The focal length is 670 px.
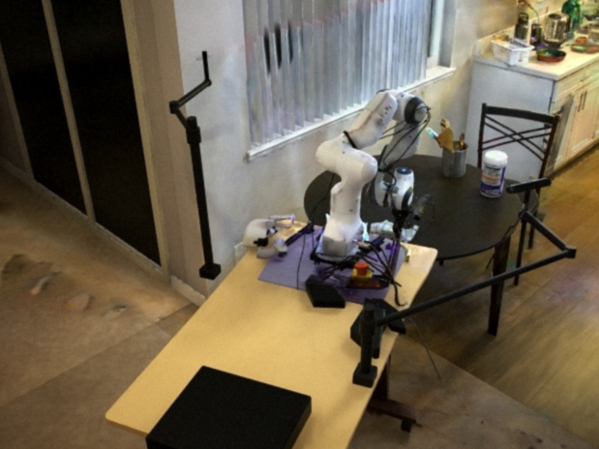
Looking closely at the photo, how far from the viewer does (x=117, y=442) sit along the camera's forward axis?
297.5 cm

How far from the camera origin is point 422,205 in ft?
9.343

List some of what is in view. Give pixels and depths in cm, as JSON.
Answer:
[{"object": "black chair", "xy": [555, 120], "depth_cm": 385.2}, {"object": "silver metal utensil holder", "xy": [451, 166], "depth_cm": 346.5}]

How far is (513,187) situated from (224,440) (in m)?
1.295

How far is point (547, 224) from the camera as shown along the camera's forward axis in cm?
451.1

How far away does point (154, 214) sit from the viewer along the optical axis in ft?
12.288

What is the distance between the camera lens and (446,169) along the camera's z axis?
3490mm

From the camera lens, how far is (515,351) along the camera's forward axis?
3435mm

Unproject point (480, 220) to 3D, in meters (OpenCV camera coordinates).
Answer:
(0.848, -0.020, 3.123)

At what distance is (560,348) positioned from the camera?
3.446m

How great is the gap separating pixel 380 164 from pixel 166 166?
51.30 inches

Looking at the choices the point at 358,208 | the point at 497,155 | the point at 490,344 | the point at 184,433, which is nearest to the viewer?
the point at 184,433

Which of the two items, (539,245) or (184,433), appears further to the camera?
(539,245)

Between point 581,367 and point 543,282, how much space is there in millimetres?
722

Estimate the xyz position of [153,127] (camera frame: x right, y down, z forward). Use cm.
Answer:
(-75.3, -50.1, 343.3)

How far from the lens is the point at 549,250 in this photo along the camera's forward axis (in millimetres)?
4237

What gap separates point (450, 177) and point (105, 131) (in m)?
1.960

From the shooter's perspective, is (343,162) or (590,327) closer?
(343,162)
